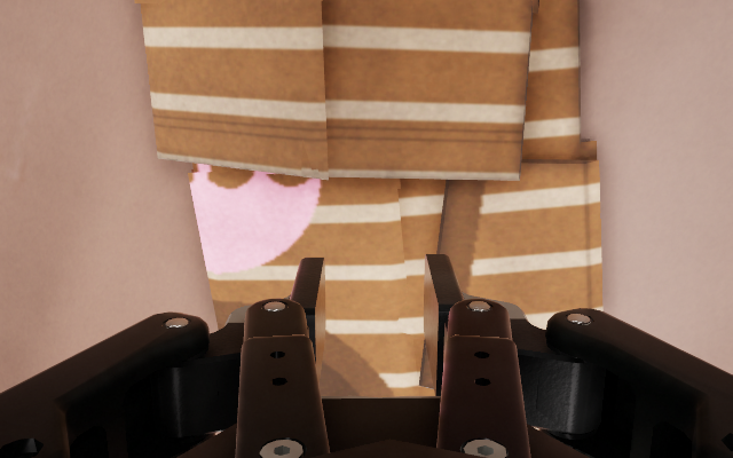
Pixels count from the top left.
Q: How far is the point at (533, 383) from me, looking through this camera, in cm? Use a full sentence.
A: From where the picture was taken, the point at (533, 383) is about 14.1 cm away.
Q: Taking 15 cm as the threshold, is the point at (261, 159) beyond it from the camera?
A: yep
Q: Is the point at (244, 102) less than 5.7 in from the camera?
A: nope
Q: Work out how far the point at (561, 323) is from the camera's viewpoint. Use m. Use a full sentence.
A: The distance between the lens and the point at (561, 323) is 0.140 m.
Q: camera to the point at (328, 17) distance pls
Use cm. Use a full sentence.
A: The z-distance from the camera to the point at (328, 17) is 26.5 cm.
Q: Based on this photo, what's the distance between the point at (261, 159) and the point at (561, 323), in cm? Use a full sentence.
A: The point at (261, 159) and the point at (561, 323) sit about 17.4 cm from each other.
